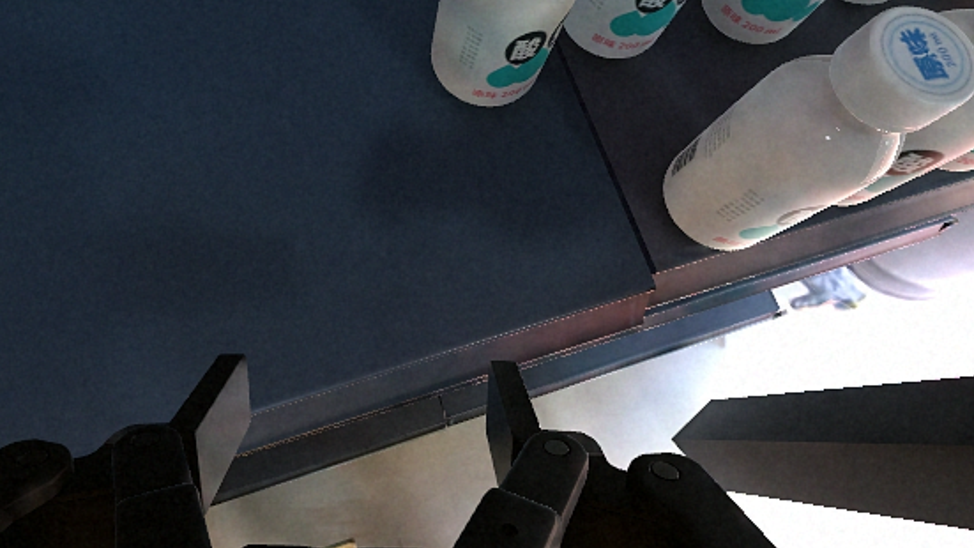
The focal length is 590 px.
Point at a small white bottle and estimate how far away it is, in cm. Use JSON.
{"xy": [778, 181], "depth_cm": 23.3}
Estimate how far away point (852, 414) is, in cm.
84.9
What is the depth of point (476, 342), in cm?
28.1
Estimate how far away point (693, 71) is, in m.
0.336
